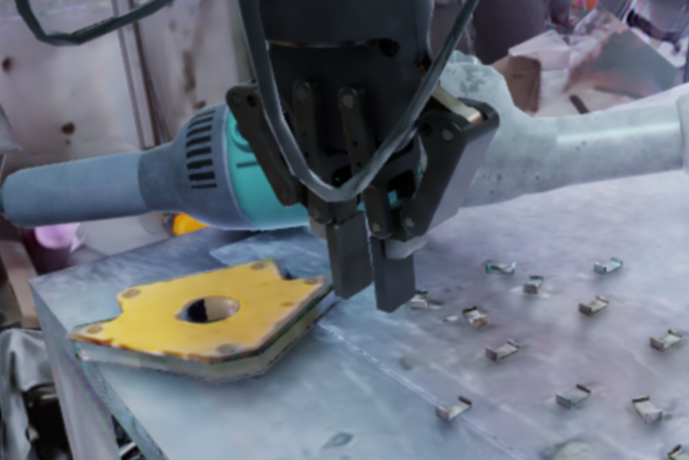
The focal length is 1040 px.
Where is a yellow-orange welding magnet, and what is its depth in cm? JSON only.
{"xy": [187, 324], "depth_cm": 54.1}
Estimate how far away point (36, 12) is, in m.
2.127
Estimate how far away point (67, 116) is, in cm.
224.0
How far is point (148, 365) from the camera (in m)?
0.531
